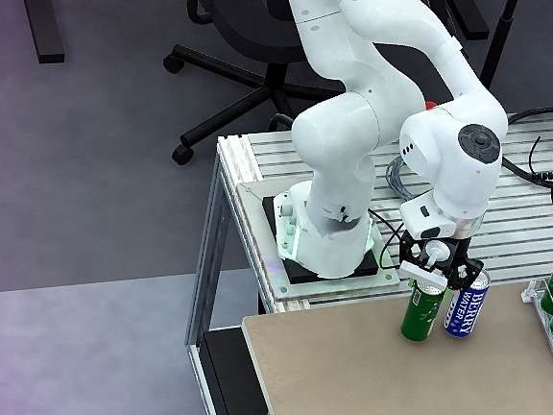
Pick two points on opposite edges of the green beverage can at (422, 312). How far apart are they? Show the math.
True span ≈ 5.2 cm
Edges: (406, 307), (435, 317)
Apparent span = √((435 - 406)² + (317 - 307)²) = 31 px
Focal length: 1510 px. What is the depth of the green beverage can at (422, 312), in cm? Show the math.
Depth = focal length · true span / apparent span = 1510 · 5.2 / 31 = 253.3 cm
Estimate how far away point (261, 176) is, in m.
2.981
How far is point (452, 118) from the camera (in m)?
2.325
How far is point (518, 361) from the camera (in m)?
2.601
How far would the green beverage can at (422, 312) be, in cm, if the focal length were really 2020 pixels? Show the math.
Depth = focal length · true span / apparent span = 2020 · 5.2 / 31 = 338.8 cm
